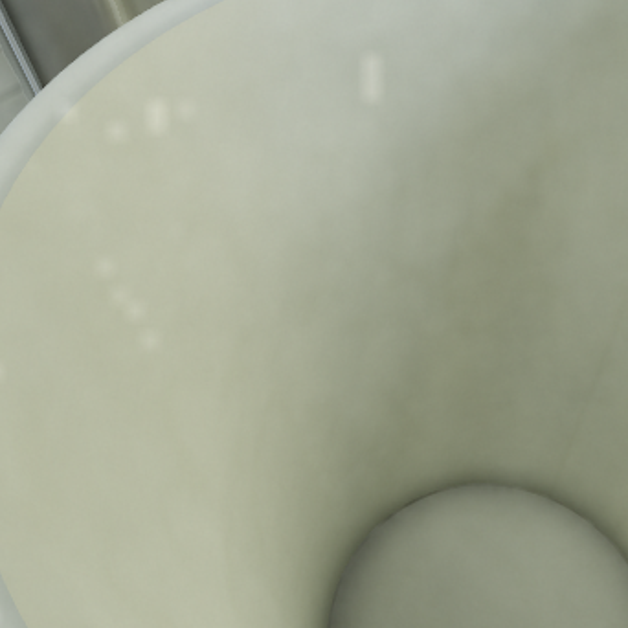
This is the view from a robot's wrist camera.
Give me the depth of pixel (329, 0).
approximately 3.0 inches

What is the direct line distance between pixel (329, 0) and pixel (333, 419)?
approximately 2.4 inches

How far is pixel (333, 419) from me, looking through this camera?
approximately 4.5 inches

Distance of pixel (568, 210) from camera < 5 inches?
yes

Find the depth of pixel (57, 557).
approximately 1.7 inches

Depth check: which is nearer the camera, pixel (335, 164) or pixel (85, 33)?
pixel (335, 164)

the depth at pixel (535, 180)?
approximately 3.7 inches

